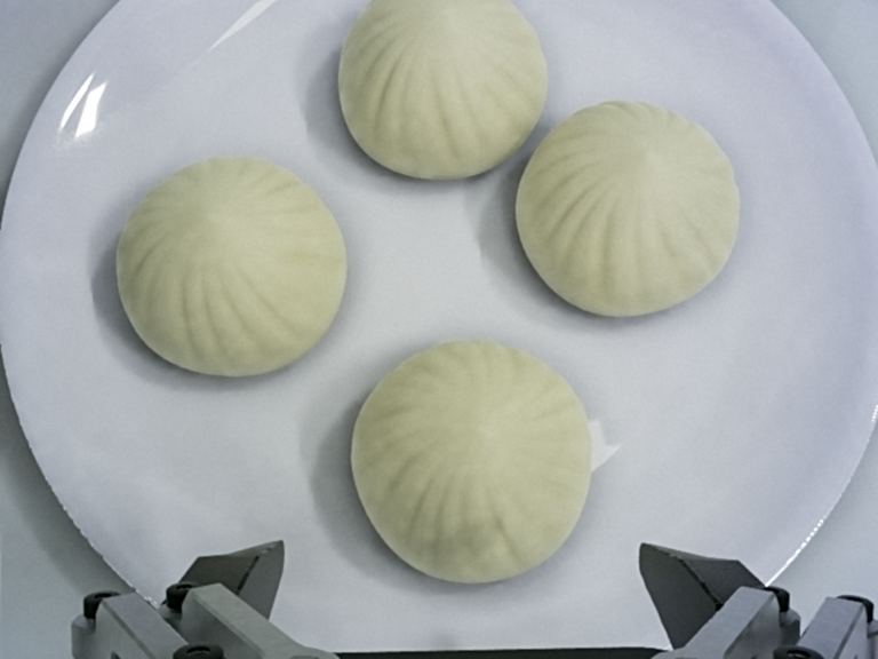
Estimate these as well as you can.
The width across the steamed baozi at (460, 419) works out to 8 cm.
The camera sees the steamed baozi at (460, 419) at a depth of 26 cm.
